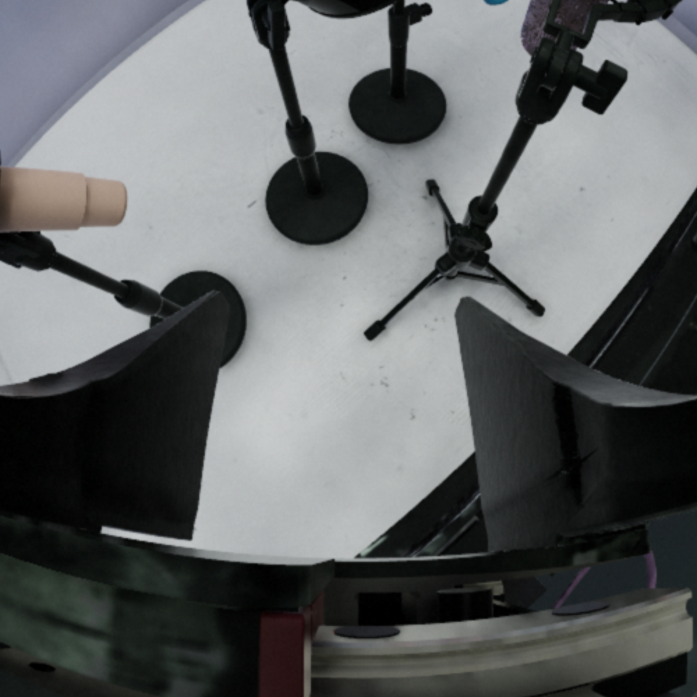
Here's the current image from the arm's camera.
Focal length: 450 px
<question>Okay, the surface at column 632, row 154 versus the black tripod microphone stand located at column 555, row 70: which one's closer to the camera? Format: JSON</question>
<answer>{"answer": "black tripod microphone stand located at column 555, row 70"}</answer>
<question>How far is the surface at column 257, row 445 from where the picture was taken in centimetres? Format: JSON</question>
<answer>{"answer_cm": 43.3}</answer>
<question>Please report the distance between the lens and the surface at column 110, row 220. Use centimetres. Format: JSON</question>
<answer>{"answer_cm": 19.4}</answer>
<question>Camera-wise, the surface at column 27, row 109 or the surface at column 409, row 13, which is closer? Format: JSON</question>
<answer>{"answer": "surface at column 409, row 13"}</answer>
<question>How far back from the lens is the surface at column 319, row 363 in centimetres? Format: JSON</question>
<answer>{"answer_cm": 43.8}</answer>
